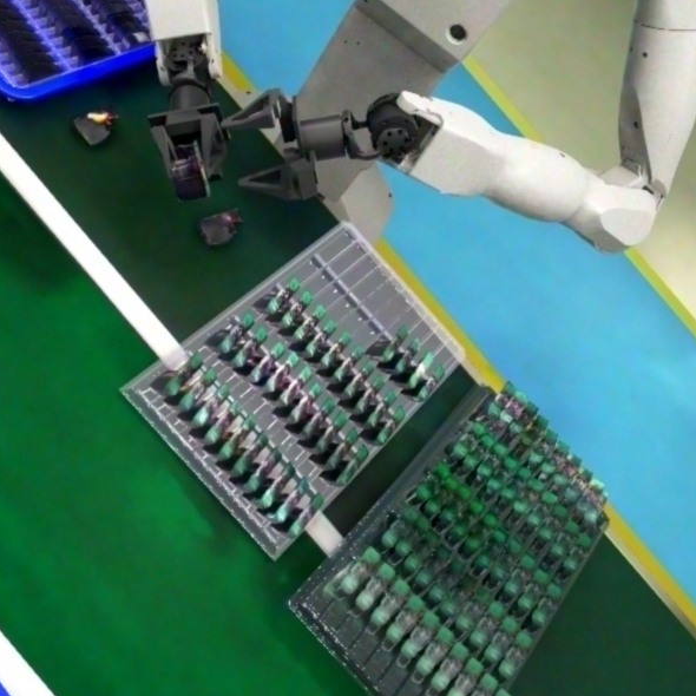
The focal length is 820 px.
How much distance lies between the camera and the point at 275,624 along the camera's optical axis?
1.118m

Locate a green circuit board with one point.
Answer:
(306, 432)

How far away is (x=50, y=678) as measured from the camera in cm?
96.5

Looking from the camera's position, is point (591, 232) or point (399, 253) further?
point (399, 253)

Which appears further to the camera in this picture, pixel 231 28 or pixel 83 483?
pixel 231 28

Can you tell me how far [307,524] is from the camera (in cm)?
114.9

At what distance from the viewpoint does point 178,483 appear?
1.138 m

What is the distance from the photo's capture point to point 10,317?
1.124m

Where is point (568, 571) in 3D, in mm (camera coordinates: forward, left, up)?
(1258, -338, -345)

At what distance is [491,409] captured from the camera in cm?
131.7

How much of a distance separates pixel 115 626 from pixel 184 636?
0.303ft

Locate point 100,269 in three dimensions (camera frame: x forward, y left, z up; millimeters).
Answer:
(1208, 368, 117)

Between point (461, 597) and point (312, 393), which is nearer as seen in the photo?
point (461, 597)

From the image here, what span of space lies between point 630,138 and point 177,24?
0.695 meters

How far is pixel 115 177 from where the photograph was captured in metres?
1.289

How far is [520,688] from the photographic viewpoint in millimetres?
1248

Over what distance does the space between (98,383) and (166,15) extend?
1.773 ft

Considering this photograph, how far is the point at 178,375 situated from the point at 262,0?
1907 millimetres
